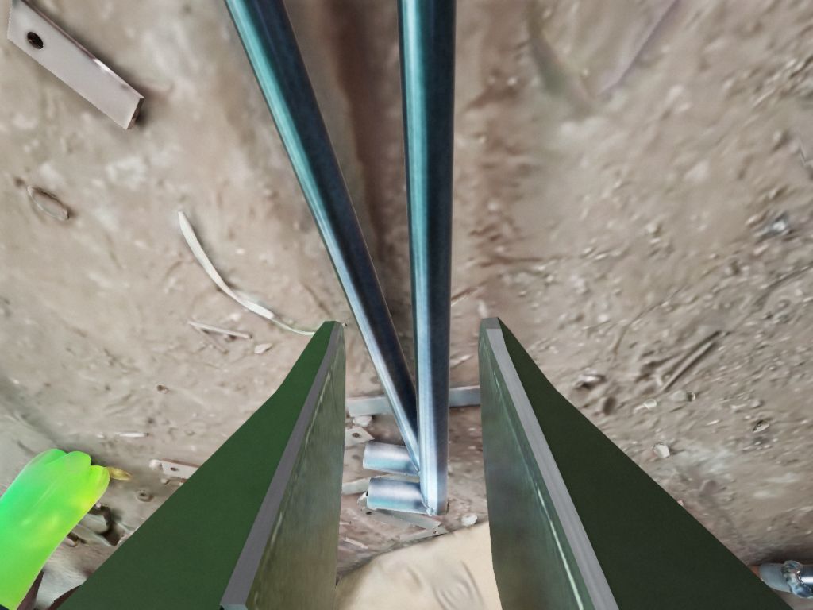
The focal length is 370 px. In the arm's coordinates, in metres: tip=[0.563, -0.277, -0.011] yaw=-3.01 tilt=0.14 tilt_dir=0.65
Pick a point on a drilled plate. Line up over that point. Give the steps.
Drilled plate: pixel (113, 88)
Going straight down, the gripper lands at: (429, 258)
Offset right in the picture ≈ -0.135 m
Offset up in the picture ≈ 0.058 m
Picture right, in the arm's axes = (cos(yaw), sin(yaw)) = (cos(-3.01), sin(-3.01)) = (-0.991, -0.131)
Picture up, in the arm's axes = (-sin(yaw), cos(yaw)) = (0.131, -0.991)
Move = offset right × picture right + offset up × picture up = -0.135 × (-0.991, -0.131) + 0.058 × (0.131, -0.991) = (0.141, -0.040) m
Target = tip + move = (0.563, -0.277) + (0.141, -0.040) = (0.704, -0.317) m
Length of the move = √(0.141² + (-0.040)²) = 0.147 m
Lined up before moving (within 0.02 m)? 0.147 ≥ 0.02, so no
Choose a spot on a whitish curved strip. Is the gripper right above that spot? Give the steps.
Whitish curved strip: pixel (255, 307)
Going straight down, the gripper lands at: (429, 258)
Offset right in the picture ≈ -0.100 m
Offset up in the picture ≈ -0.050 m
Picture right, in the arm's axes = (cos(yaw), sin(yaw)) = (cos(-3.01), sin(-3.01)) = (-0.991, -0.131)
Picture up, in the arm's axes = (-sin(yaw), cos(yaw)) = (0.131, -0.991)
Move = offset right × picture right + offset up × picture up = -0.100 × (-0.991, -0.131) + (-0.050) × (0.131, -0.991) = (0.093, 0.063) m
Target = tip + move = (0.563, -0.277) + (0.093, 0.063) = (0.656, -0.214) m
Length of the move = √(0.093² + 0.063²) = 0.112 m
Lined up (within 0.02 m)? 0.112 ≥ 0.02, so no
